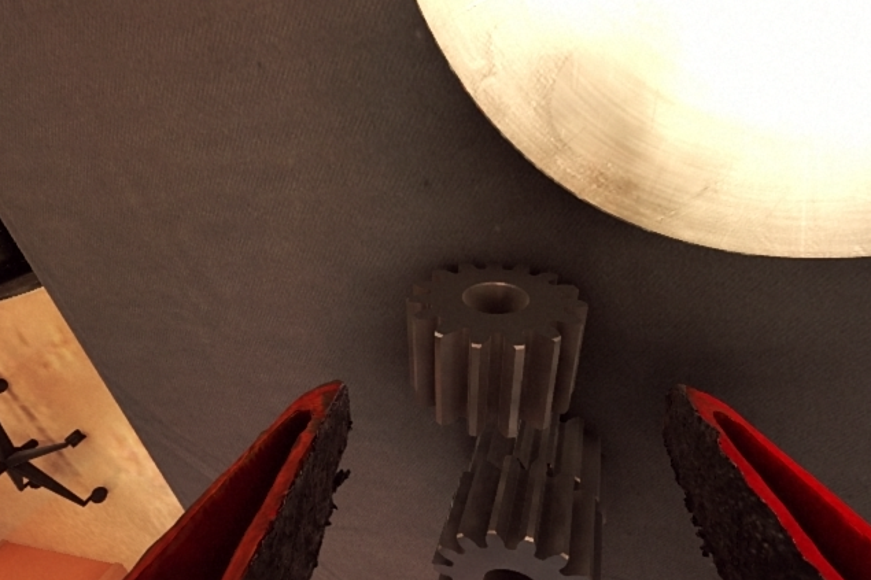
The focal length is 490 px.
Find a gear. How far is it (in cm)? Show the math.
Position in the image: (510, 556)
Opposite edges: (445, 520), (601, 570)
Apparent size = √((601 - 445)² + (570 - 520)²) = 164 px
Real size ≈ 4.0 cm
Distance = focal length · real size / apparent size = 490 · 4.0 / 164 = 12.0 cm
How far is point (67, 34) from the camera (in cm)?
13.7
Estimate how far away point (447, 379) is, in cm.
10.9
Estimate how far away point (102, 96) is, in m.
0.144
